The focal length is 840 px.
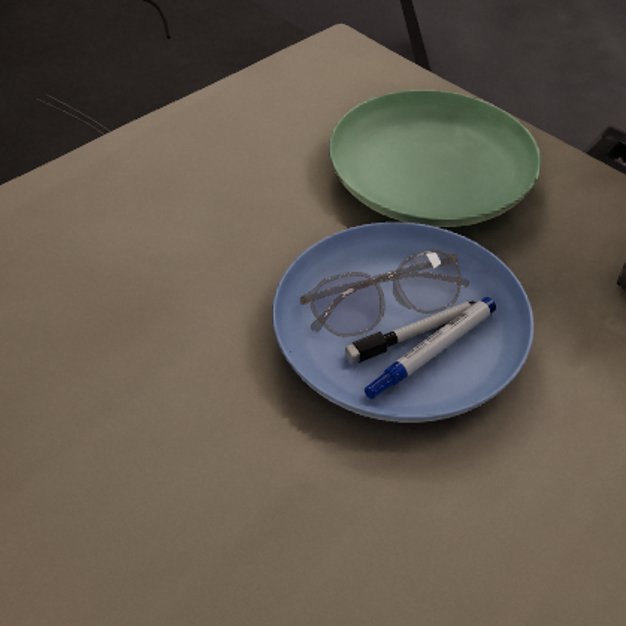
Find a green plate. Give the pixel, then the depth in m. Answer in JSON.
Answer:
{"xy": [398, 177], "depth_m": 0.754}

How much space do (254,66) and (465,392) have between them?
0.460 meters

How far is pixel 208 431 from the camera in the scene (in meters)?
0.581

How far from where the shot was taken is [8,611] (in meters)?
0.501

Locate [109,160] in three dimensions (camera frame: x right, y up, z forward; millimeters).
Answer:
(-186, 140, 776)

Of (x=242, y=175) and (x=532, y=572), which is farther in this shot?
(x=242, y=175)

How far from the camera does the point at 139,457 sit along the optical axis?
1.860 feet

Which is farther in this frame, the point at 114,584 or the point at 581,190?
the point at 581,190

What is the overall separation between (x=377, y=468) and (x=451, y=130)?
1.243 ft

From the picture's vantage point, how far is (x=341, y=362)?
0.614 m

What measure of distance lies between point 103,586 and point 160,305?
0.220m

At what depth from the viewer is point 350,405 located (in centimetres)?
56.2

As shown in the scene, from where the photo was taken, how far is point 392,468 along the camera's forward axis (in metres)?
0.561

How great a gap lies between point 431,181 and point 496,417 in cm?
25.2

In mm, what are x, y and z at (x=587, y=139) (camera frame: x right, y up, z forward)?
(699, 440, 2090)

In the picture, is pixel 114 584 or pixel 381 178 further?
pixel 381 178

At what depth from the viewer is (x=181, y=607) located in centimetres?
50.2

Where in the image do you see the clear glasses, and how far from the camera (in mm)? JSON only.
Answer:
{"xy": [347, 308], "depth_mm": 629}

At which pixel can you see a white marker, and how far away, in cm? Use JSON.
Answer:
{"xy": [417, 356], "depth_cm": 59.9}

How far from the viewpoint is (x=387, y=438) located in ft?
1.890
